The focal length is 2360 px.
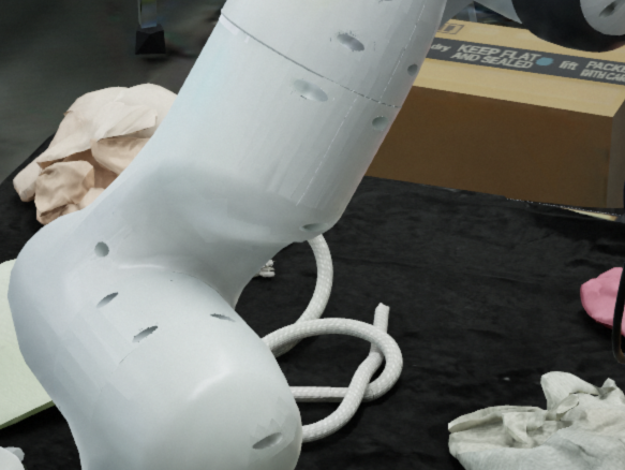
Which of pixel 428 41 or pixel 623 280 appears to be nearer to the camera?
pixel 428 41

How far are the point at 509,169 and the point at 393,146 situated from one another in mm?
136

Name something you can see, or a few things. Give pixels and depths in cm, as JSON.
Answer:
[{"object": "white rope", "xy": [365, 371], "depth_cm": 182.9}]

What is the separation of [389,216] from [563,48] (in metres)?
0.629

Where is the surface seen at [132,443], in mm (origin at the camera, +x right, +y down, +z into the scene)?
(-92, 107, 1209)

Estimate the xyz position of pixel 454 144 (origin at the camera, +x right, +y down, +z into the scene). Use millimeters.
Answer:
(156, -100, 2598)

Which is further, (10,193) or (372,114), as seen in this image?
(10,193)

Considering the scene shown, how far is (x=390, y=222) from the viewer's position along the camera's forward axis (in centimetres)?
212.5

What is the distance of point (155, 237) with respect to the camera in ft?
4.240

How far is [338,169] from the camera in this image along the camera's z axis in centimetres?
124.8

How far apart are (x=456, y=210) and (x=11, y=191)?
0.410m

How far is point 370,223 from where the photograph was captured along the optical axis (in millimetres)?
2122

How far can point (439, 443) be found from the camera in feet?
5.866

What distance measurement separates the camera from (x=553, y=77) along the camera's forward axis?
2.612 meters

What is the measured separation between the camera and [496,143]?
257.7cm

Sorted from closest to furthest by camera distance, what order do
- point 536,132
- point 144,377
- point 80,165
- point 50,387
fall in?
1. point 144,377
2. point 50,387
3. point 80,165
4. point 536,132

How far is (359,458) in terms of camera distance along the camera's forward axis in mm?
1766

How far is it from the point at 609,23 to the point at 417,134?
1.373 meters
